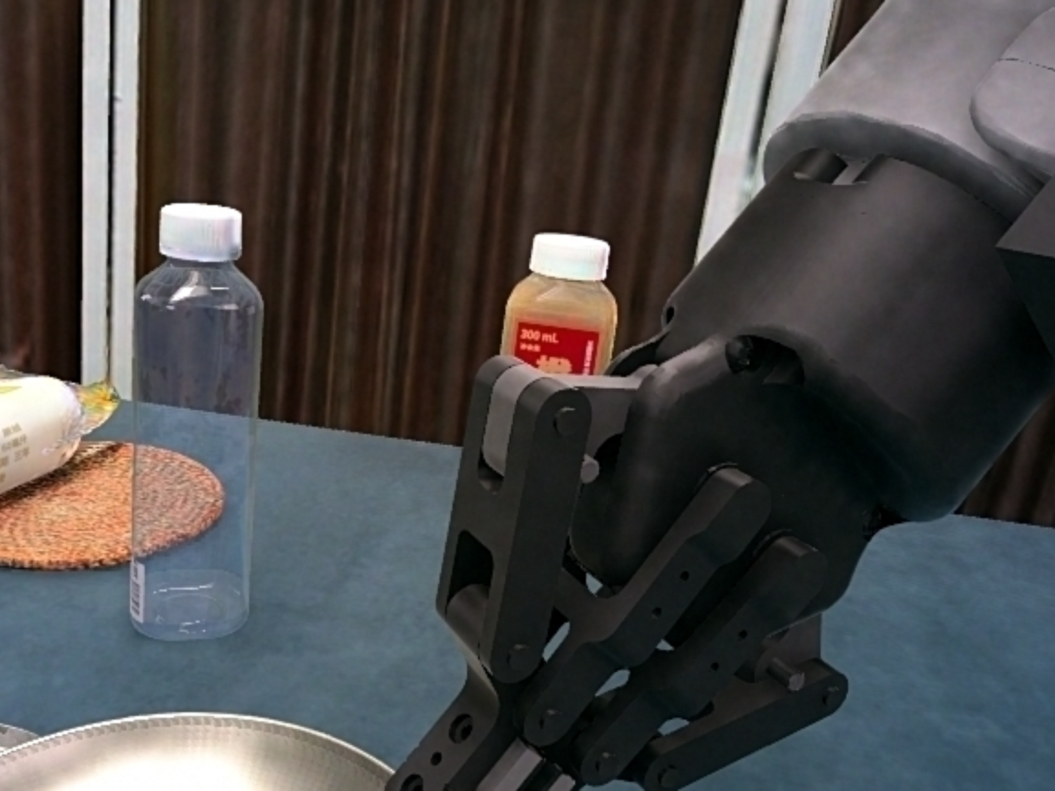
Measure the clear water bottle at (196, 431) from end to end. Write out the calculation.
Actual size: about 15.6 cm
Edge pixels: (194, 638), (199, 260)
Size in pixels = sqrt((199 - 194)^2 + (638 - 260)^2) = 378 px
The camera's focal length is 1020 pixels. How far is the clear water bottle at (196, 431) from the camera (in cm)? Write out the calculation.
Depth = focal length * actual size / size in pixels = 1020 * 15.6 / 378 = 42.1 cm
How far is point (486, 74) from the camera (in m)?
0.69
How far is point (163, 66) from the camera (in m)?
0.79
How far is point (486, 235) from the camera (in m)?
0.72
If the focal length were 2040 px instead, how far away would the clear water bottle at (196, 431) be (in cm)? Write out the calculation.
Depth = focal length * actual size / size in pixels = 2040 * 15.6 / 378 = 84.2 cm
